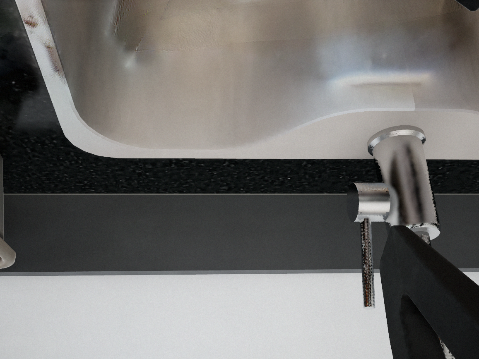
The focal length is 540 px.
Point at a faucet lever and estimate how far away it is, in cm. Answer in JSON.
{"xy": [359, 197], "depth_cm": 47.3}
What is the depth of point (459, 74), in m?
0.495
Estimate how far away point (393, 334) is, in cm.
11.6
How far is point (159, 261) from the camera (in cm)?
58.2
